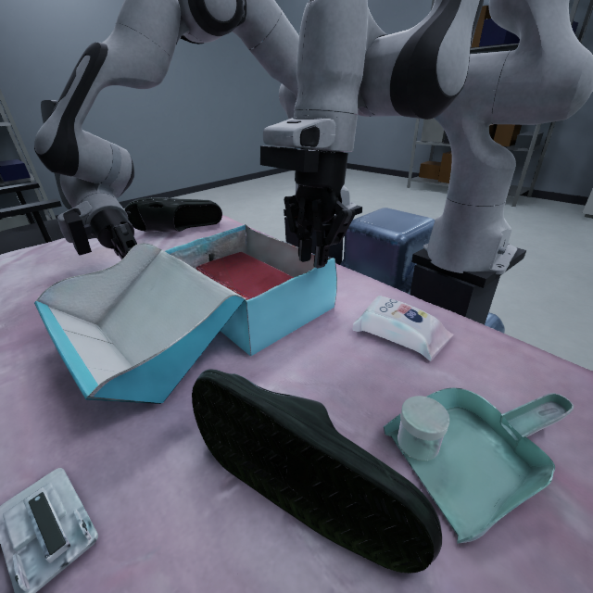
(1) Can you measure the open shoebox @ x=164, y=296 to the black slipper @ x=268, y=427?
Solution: 34.5 centimetres
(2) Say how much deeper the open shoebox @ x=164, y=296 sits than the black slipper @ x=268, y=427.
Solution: 25.2 centimetres
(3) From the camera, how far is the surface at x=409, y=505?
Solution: 26.4 centimetres
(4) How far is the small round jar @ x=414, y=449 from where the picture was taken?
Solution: 36.2 centimetres
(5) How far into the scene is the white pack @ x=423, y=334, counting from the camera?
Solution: 51.0 centimetres
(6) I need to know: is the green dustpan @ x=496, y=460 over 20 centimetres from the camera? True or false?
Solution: True
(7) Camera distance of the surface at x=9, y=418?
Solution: 44.6 centimetres
